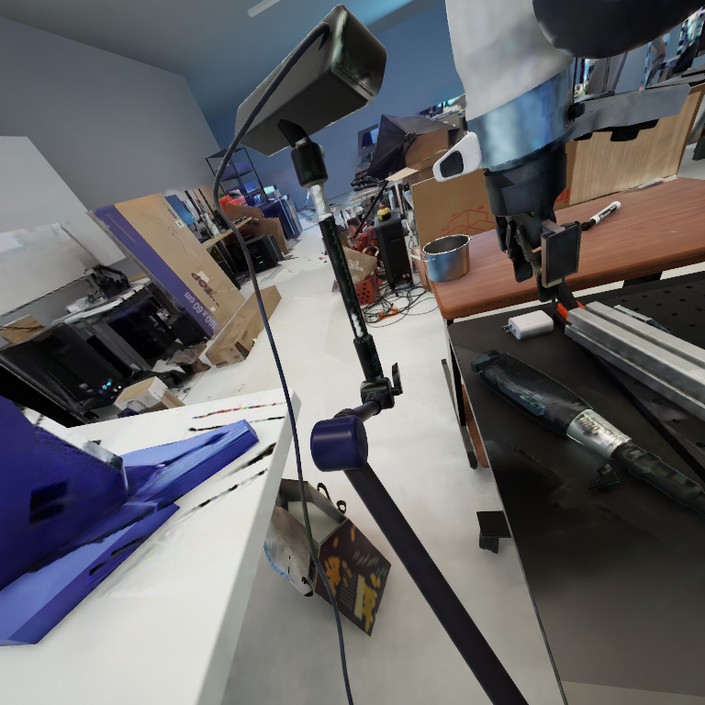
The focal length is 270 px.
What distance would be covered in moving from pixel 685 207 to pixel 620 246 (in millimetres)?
183

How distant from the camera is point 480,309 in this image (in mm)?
508

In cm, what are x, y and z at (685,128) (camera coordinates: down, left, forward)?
(-49.0, -72.6, 59.3)

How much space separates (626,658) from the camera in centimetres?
17.8

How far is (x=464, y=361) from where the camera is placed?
425mm

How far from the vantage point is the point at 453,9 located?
226 mm

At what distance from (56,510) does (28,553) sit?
46 mm

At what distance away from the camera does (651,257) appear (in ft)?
1.453

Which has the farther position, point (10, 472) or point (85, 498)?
point (85, 498)

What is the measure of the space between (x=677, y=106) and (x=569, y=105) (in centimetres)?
7.8

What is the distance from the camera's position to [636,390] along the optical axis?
295 millimetres

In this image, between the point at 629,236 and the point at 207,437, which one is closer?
the point at 207,437

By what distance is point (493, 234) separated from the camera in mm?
712

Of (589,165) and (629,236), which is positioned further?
(589,165)

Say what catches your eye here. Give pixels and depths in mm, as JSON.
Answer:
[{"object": "black cabinet", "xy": [384, 234], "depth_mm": 2044}, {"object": "white charger", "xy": [532, 326], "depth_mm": 405}, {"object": "silver pot", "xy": [453, 256], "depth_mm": 554}]

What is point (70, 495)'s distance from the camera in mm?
254

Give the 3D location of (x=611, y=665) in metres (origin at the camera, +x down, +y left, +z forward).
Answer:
(0.205, -0.170, 0.178)

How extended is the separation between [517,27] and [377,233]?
1.939 meters
